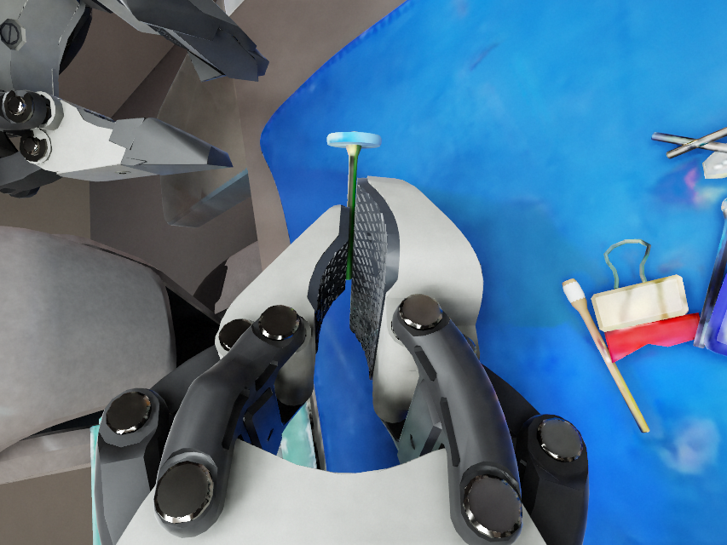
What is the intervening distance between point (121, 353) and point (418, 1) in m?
0.38

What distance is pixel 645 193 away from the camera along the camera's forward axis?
0.14 metres

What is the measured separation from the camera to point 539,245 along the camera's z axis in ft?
0.49

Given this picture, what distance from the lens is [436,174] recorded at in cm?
17.6

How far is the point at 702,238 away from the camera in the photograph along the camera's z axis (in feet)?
0.41

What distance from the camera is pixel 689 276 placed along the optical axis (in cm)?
12.7

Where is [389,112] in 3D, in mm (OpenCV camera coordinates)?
(11, -70, 194)

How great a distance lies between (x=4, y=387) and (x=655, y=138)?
1.357 ft

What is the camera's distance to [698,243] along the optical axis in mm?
127

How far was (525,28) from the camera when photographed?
16.3cm

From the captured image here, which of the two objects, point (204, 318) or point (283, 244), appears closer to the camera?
point (283, 244)

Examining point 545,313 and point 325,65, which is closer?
point 545,313

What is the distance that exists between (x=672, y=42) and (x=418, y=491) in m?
0.15

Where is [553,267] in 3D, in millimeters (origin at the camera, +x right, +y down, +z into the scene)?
(61, -2, 147)

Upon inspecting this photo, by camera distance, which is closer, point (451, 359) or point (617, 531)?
point (451, 359)

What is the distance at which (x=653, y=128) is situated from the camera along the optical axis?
0.14 meters

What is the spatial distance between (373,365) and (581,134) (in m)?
0.10
